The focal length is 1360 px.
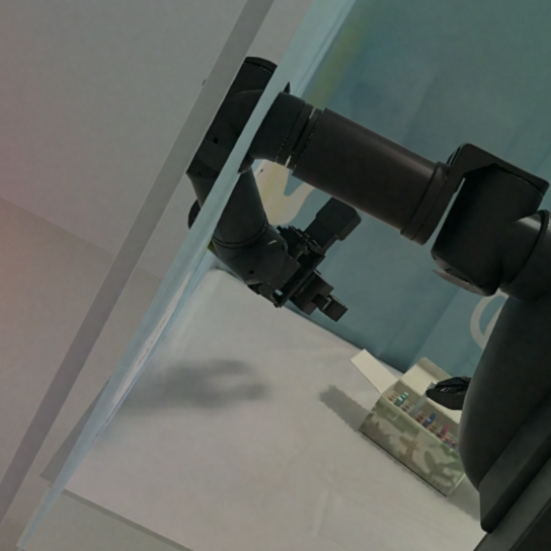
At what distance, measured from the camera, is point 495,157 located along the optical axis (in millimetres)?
1471

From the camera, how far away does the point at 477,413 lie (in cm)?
156.3

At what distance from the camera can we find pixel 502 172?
57.99 inches

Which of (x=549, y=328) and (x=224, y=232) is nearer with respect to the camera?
(x=549, y=328)

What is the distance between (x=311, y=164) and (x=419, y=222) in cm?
13.3

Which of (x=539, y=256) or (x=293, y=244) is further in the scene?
(x=293, y=244)

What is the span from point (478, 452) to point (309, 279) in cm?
42.7

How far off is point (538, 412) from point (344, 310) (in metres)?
0.570

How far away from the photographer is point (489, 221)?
4.812 feet

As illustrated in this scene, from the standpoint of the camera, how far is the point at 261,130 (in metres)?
1.473

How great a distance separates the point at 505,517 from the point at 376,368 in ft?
2.309

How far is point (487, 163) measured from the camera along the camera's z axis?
4.822 ft

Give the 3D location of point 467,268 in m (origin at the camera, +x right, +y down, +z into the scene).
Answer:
(0.206, -0.007, 1.464)

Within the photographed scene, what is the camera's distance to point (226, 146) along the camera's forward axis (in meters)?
1.493

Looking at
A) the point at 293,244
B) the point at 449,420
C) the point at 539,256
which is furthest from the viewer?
the point at 449,420

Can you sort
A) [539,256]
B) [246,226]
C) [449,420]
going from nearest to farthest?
[539,256] → [246,226] → [449,420]

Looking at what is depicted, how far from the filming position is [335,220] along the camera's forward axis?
6.147ft

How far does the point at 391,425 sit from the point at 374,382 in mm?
72

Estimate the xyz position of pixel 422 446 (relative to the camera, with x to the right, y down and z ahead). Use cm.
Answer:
(22.7, 26.3, 209.3)

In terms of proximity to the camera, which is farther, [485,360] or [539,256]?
[485,360]

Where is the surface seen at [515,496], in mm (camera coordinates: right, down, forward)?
(257, 238, 1458)

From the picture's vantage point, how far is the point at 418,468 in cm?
210.6

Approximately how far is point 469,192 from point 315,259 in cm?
43.3
